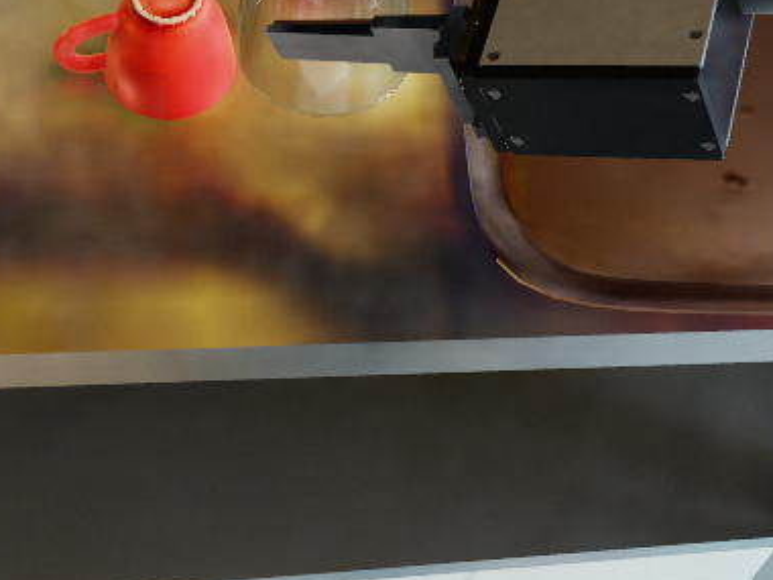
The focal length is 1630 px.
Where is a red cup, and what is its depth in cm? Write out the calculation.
Pixel: (159, 55)
Edges: (109, 89), (221, 10)
Size in the image = sqrt((221 - 109)**2 + (89 - 10)**2) = 137 px
Physical size ~ 6.8 cm
Depth = focal length * physical size / size in the image = 1630 * 6.8 / 137 = 80.9 cm
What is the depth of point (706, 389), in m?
1.321
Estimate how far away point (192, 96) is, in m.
0.779
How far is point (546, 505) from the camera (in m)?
1.255
